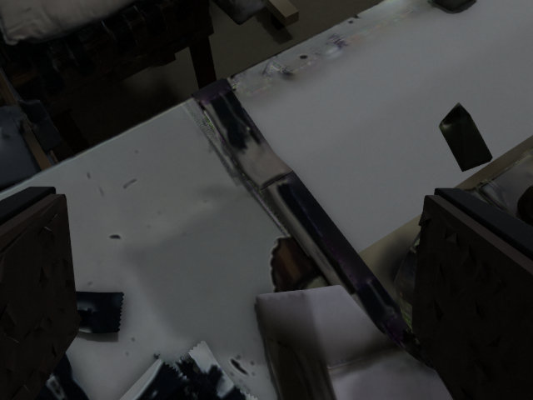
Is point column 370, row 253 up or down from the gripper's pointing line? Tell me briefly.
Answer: Move down.
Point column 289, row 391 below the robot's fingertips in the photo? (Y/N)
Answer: Y.
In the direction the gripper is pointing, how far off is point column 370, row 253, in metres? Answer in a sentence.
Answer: The remaining forward travel before the fingers are even with point column 370, row 253 is 0.315 m.
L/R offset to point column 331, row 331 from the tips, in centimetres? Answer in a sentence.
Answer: The sideways correction needed to align the end effector with point column 331, row 331 is 5.3 cm right.
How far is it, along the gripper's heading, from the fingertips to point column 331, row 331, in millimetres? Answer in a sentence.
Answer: The fingertips would draw level with point column 331, row 331 after a forward move of 220 mm.
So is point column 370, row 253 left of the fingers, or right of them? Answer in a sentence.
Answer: With the gripper as reference, point column 370, row 253 sits to the right.
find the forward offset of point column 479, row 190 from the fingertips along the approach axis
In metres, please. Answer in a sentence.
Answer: The axial distance from the jaws to point column 479, row 190 is 0.116 m.
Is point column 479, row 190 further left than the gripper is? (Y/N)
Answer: N
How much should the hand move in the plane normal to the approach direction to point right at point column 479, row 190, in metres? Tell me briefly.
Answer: Shift 0.093 m right and 0.017 m down.
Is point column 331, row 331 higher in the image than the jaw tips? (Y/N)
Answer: N.
